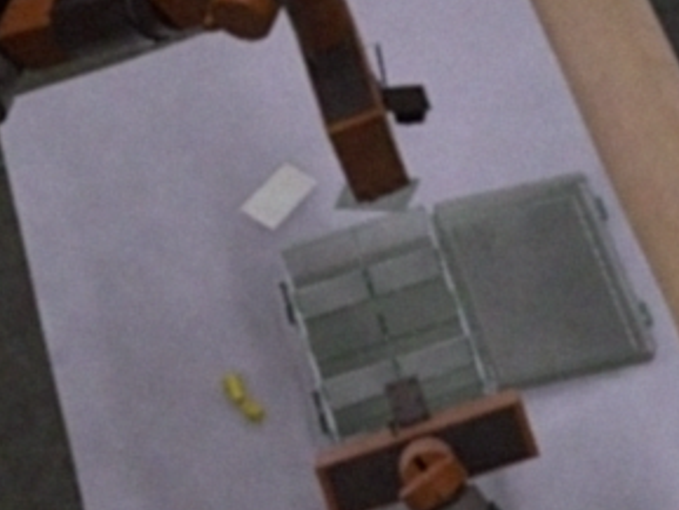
- i need the depth for the divider at (365, 381)
Use cm. Roughly is fine. Format: JSON
- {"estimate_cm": 198}
- i need the depth for pixel (534, 450)
Use cm. Roughly is fine. Format: JSON
- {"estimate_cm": 177}
- i need the depth for pixel (344, 163)
Use cm. Roughly is fine. Format: JSON
- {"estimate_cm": 180}
- i need the depth for pixel (76, 24)
Use cm. Roughly is fine. Format: JSON
- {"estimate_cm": 180}
